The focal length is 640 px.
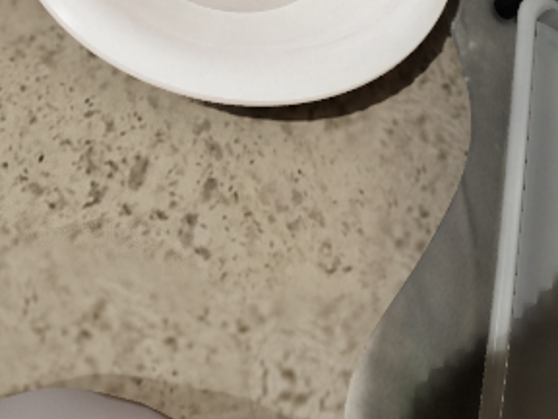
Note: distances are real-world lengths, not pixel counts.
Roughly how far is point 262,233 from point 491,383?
12.7 cm

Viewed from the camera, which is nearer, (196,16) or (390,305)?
(196,16)

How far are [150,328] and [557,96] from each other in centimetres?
25.0

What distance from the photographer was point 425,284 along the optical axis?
323mm

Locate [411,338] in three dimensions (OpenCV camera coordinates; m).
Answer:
(0.068, 0.066, 0.317)

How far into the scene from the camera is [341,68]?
0.278 m

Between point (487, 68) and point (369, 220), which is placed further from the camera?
point (487, 68)

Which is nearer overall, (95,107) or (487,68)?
(95,107)

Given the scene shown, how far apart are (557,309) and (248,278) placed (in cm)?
16.5

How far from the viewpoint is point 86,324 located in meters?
0.272

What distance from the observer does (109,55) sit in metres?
0.249

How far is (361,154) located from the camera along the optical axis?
1.065 feet

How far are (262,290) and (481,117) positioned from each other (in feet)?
0.513

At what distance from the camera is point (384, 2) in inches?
11.80

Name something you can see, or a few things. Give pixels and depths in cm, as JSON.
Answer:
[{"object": "white plate", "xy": [212, 24], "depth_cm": 28.8}]

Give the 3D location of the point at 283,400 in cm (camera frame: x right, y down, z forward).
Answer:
(0.1, 9.0, 29.6)

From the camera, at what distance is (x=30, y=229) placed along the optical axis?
10.61 inches

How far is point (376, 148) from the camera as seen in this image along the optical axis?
1.075 feet
